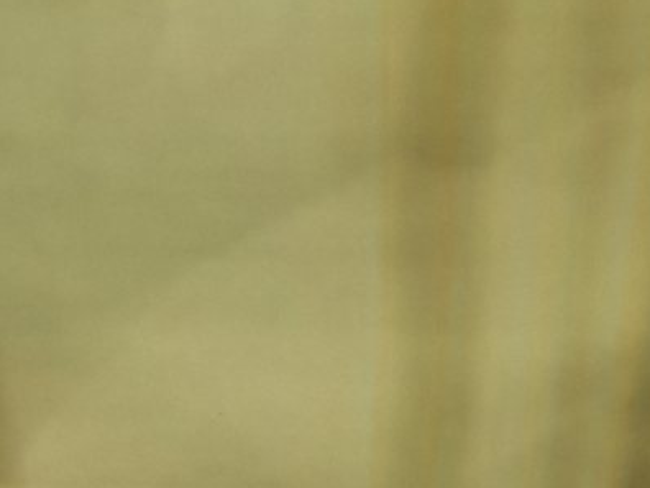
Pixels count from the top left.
Query: what depth is the point at (530, 303) at
Give it in cm.
Result: The camera is 7.7 cm from the point at (530, 303).
Query: Need depth of the point at (534, 133) from the camera. Give it in cm.
Result: About 7.1 cm.
Query: Is the point at (105, 189) at less than 20 cm from the camera? Reply YES or NO.
Result: YES
Query: How far is the point at (105, 189) away from the point at (534, 133)? Give it in cm.
Result: approx 2.6 cm
